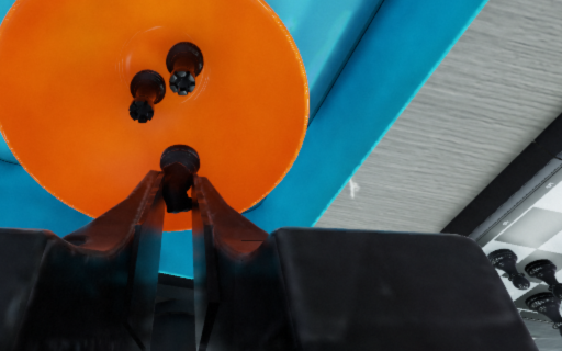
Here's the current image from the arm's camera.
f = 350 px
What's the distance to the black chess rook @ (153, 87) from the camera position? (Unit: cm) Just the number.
15.1
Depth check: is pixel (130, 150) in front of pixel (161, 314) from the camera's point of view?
yes
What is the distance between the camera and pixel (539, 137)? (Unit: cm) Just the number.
23.9
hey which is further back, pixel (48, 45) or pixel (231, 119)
pixel (231, 119)
